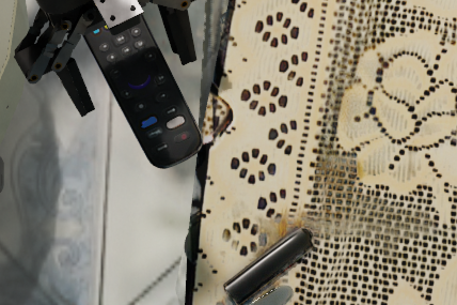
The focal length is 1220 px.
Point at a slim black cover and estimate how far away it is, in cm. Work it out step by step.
Location: (271, 257)
Edges: (230, 295), (310, 233)
Size in pixels = √((310 − 230)² + (295 − 233)²) = 101 px
Real size ≈ 8.2 cm
Distance from the camera = focal length × real size / size in pixels = 1220 × 8.2 / 101 = 99.0 cm
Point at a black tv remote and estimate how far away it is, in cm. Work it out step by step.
Location: (125, 75)
Edges: (118, 105), (173, 78)
Size in pixels = √((173 − 118)² + (105 − 78)²) = 61 px
Real size ≈ 5.0 cm
Distance from the camera = focal length × real size / size in pixels = 1220 × 5.0 / 61 = 100.0 cm
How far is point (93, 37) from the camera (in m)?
0.98
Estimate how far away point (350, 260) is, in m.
0.98
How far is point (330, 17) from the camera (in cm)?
100.9
